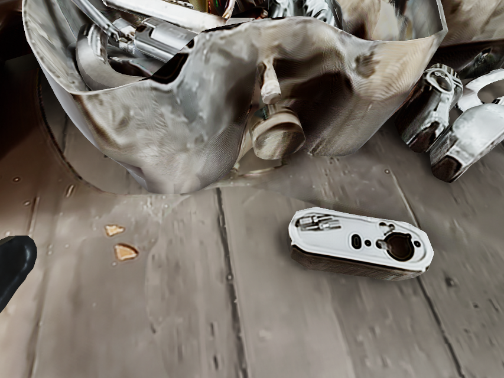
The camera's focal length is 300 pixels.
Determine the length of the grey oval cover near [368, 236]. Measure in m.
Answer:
About 0.131 m
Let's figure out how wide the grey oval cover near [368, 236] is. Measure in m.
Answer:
About 0.056 m
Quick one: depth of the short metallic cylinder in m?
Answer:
About 0.293 m
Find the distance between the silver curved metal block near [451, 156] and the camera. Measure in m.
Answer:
About 0.318 m
